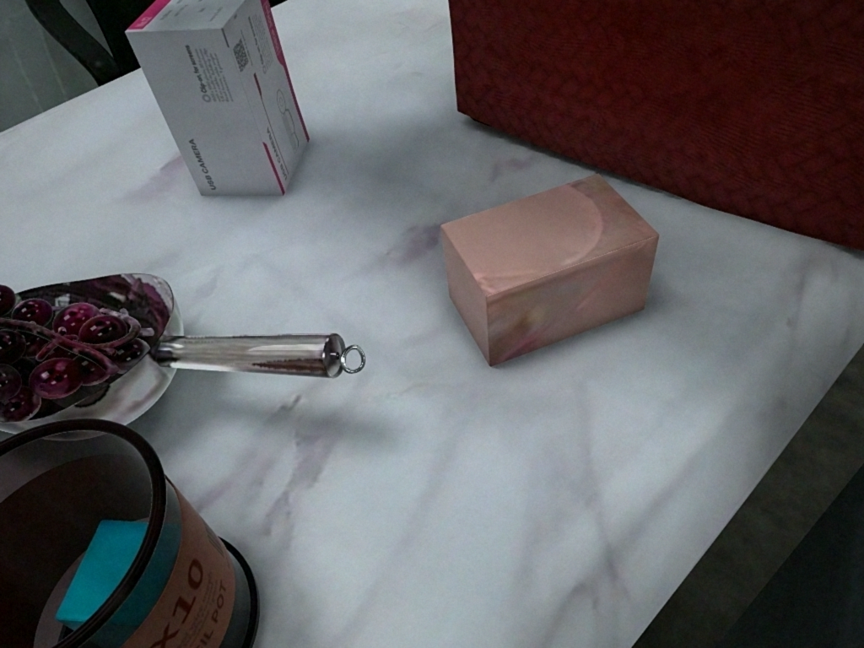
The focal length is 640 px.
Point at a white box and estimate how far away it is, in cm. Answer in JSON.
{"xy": [202, 52], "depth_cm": 39.8}
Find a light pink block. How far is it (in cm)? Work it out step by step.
Pixel: (548, 256)
Opposite edges: (451, 301), (652, 227)
Span in the image = sqrt((652 - 451)^2 + (301 - 227)^2) = 214 px
Actual span: about 11.5 cm
Depth = focal length * actual span / span in the image = 640 * 11.5 / 214 = 34.4 cm
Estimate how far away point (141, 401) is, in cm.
31.8
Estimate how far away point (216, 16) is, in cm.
39.7
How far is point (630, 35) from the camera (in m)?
0.376
